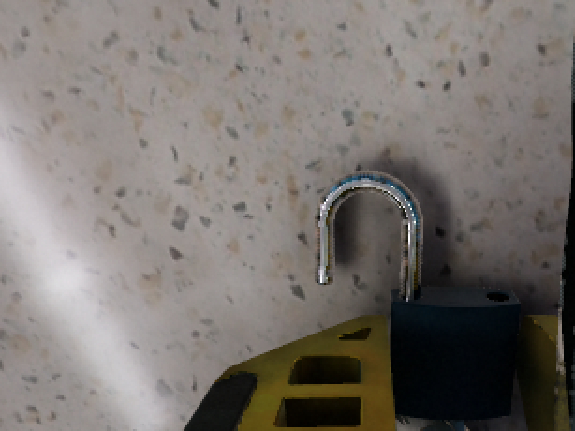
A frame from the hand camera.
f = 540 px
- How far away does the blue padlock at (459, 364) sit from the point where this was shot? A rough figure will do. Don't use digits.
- ten centimetres
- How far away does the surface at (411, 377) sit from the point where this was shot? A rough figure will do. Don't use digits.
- ten centimetres
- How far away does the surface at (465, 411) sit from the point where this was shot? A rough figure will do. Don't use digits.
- ten centimetres
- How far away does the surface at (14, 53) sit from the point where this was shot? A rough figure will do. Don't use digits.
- eleven centimetres
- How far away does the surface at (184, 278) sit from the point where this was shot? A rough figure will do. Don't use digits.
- twelve centimetres
